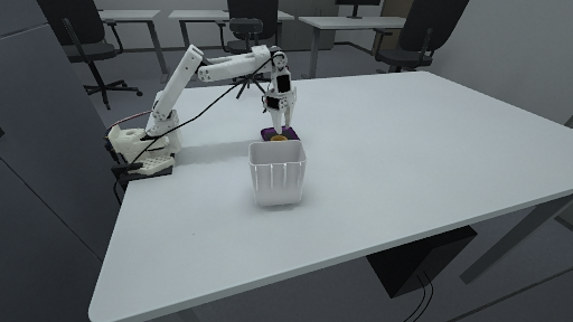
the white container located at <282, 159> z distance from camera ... 41.5 cm
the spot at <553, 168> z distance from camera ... 51.9 cm
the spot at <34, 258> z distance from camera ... 51.7 cm
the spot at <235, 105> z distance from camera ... 73.0 cm
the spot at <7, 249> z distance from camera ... 46.2 cm
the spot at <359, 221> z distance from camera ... 38.6 cm
